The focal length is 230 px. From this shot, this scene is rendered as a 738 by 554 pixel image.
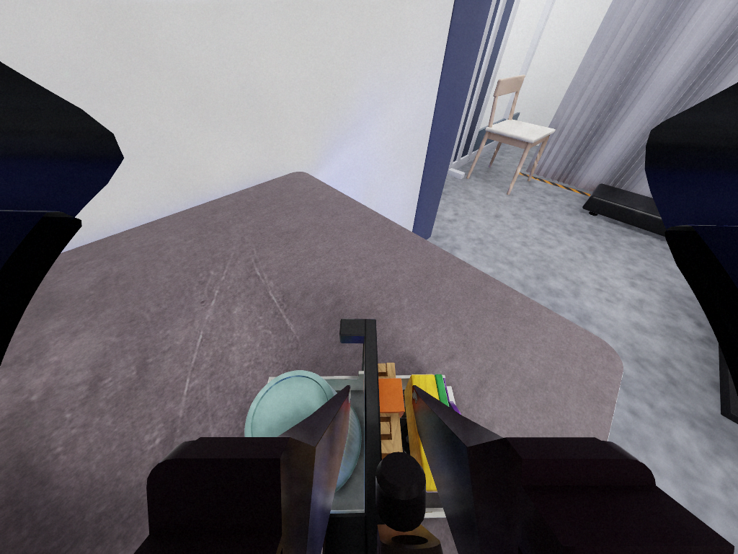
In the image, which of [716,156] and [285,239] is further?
[285,239]

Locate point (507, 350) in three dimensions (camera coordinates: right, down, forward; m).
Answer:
(0.185, 0.099, 0.307)

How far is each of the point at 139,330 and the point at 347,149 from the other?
2.347 ft

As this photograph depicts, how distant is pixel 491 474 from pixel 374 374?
76 mm

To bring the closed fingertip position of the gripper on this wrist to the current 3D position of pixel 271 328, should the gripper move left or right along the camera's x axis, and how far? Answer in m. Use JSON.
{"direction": "left", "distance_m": 0.146}

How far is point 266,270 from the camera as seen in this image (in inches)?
15.85

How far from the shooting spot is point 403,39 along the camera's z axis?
69.9 centimetres

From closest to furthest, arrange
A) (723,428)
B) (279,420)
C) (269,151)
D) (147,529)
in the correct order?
(279,420) < (147,529) < (269,151) < (723,428)

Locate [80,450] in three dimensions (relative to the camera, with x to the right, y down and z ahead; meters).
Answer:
(-0.291, 0.175, 0.232)

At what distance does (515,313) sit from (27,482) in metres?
0.575

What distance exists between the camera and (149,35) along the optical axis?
0.374 m

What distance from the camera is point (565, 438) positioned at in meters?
0.054

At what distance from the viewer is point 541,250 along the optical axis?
1.602m

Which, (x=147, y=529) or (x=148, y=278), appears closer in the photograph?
(x=147, y=529)

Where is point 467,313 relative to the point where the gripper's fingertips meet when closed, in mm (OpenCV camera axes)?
(142, -11, 220)

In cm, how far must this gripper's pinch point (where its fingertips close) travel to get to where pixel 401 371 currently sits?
17.3

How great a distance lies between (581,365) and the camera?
0.295m

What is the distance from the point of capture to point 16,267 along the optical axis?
1.0 cm

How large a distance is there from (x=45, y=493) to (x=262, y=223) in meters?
0.427

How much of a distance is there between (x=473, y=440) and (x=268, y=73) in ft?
2.341

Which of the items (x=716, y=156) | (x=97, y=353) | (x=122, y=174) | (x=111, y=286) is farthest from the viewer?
(x=122, y=174)

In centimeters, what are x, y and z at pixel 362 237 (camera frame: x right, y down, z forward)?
(-1.4, -8.0, 46.6)

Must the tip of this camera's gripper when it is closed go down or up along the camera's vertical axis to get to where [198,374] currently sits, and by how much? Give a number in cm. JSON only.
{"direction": "down", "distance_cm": 5.3}

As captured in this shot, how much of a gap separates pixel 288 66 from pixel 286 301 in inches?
21.73

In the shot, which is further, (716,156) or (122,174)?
(122,174)

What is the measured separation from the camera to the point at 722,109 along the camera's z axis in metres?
0.010

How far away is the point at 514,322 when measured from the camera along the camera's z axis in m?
0.337
